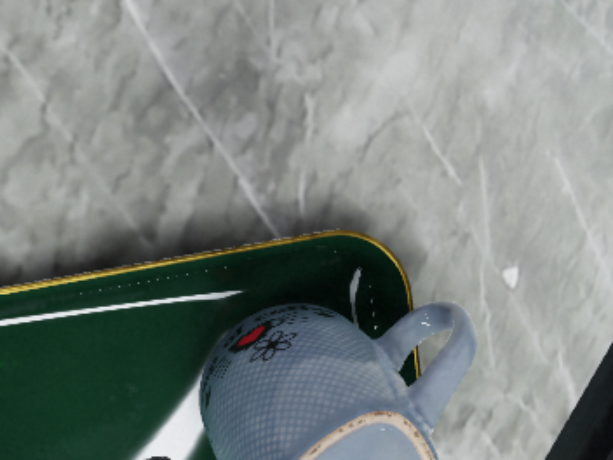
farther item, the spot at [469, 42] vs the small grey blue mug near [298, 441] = The spot at [469, 42].
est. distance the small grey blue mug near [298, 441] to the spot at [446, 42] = 7.1 in.
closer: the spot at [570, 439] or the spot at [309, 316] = The spot at [309, 316].
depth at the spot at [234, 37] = 10.2 in.
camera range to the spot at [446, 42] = 11.2 in.
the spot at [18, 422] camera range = 9.6 in.
